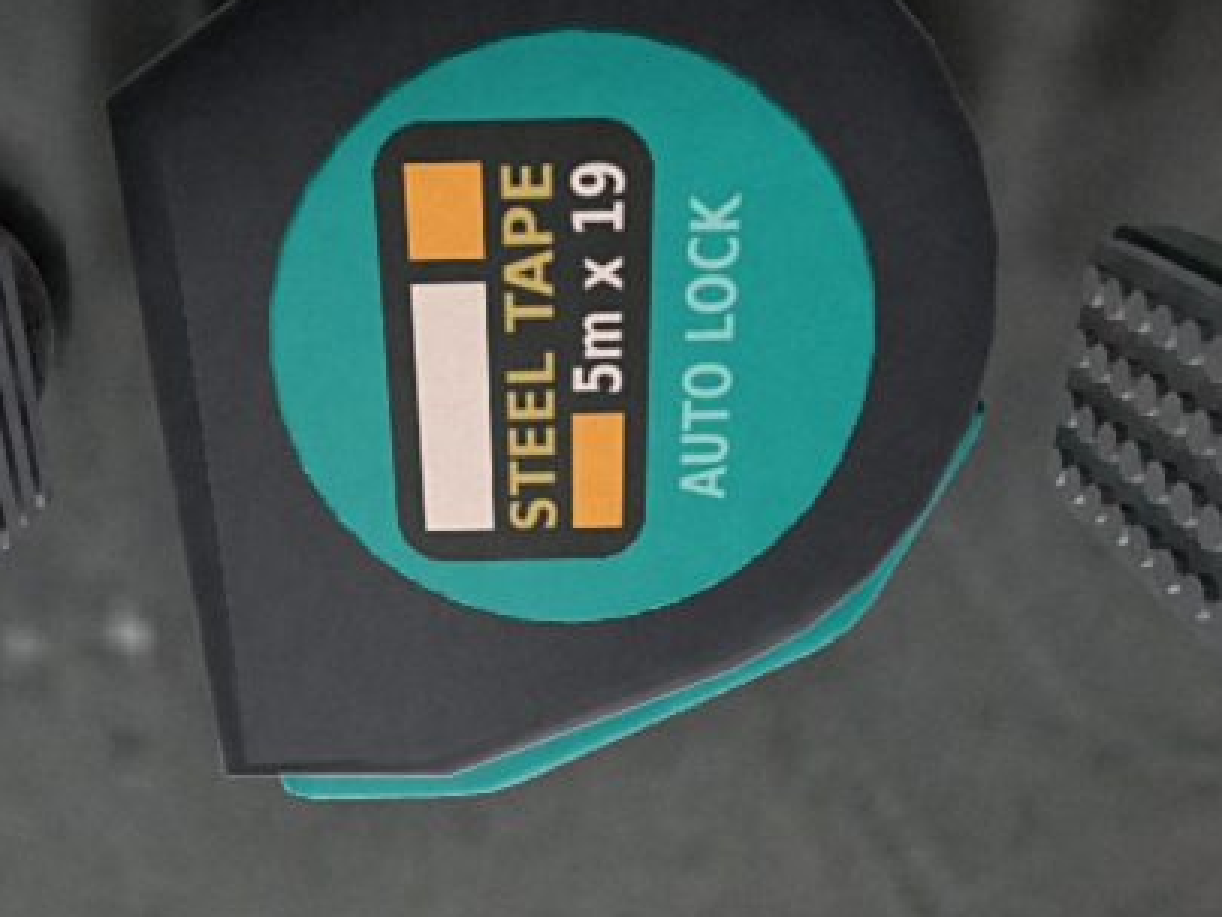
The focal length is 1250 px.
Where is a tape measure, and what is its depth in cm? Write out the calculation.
Position in the image: (511, 203)
Edges: (148, 348), (965, 113)
Span in pixels = sqrt((965 - 148)^2 + (348 - 113)^2) = 850 px
Actual span ≈ 6.6 cm
Depth = focal length * actual span / span in pixels = 1250 * 6.6 / 850 = 9.7 cm
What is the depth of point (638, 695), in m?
0.117
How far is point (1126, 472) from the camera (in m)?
0.095
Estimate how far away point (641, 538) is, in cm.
10.9
